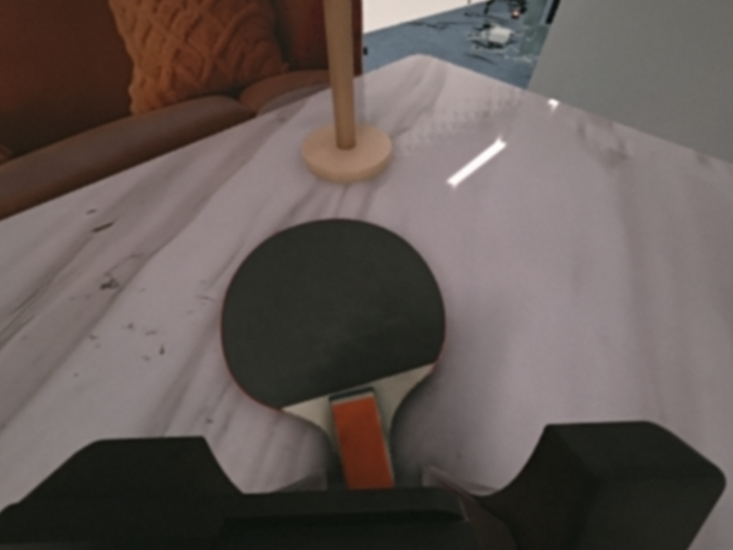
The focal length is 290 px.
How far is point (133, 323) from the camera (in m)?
0.199
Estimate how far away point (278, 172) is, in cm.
28.9
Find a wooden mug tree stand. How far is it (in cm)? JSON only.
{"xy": [343, 159], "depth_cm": 27.8}
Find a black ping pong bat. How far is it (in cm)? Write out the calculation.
Position in the image: (349, 322)
Opposite edges: (221, 309), (425, 378)
Size in pixels = √((425 - 221)² + (378 - 309)²) = 215 px
Physical size ≈ 13.9 cm
Depth = focal length × physical size / size in pixels = 290 × 13.9 / 215 = 18.7 cm
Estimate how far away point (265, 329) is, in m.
0.185
